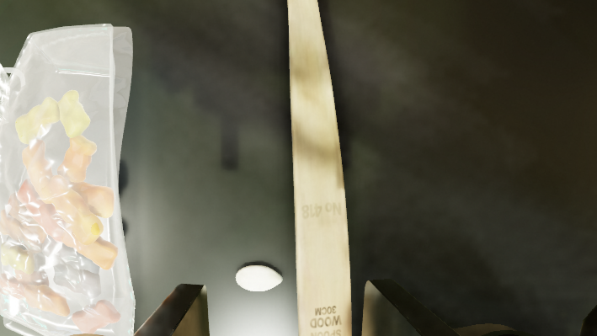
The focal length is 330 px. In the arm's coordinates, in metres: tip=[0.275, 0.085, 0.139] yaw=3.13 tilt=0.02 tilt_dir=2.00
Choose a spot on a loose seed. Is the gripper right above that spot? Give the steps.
Loose seed: at (248, 276)
Where the gripper would land: (280, 258)
Offset right in the image ≈ -0.013 m
Offset up in the image ≈ -0.007 m
Image right, in the arm's axes = (cos(yaw), sin(yaw)) = (cos(3.13), sin(3.13)) = (-1.000, 0.012)
Image up, in the arm's axes = (-sin(yaw), cos(yaw)) = (-0.012, -1.000)
Move = offset right * image right + offset up * image up = -0.013 * (-1.000, 0.012) + (-0.007) * (-0.012, -1.000) = (0.013, 0.007) m
New position = tip + move = (0.275, 0.085) + (0.013, 0.007) = (0.288, 0.092) m
Length of the move = sqrt(0.013^2 + 0.007^2) = 0.015 m
Lined up (within 0.02 m)? 0.015 < 0.02, so yes
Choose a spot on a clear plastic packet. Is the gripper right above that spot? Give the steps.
Clear plastic packet: at (76, 270)
Where the gripper would land: (280, 258)
Offset right in the image ≈ -0.079 m
Offset up in the image ≈ -0.004 m
Image right, in the arm's axes = (cos(yaw), sin(yaw)) = (cos(3.13), sin(3.13)) = (-1.000, 0.012)
Image up, in the arm's axes = (-sin(yaw), cos(yaw)) = (-0.012, -1.000)
Move = offset right * image right + offset up * image up = -0.079 * (-1.000, 0.012) + (-0.004) * (-0.012, -1.000) = (0.079, 0.003) m
New position = tip + move = (0.275, 0.085) + (0.079, 0.003) = (0.354, 0.088) m
Length of the move = sqrt(0.079^2 + 0.003^2) = 0.079 m
Lined up (within 0.02 m)? 0.079 >= 0.02, so no
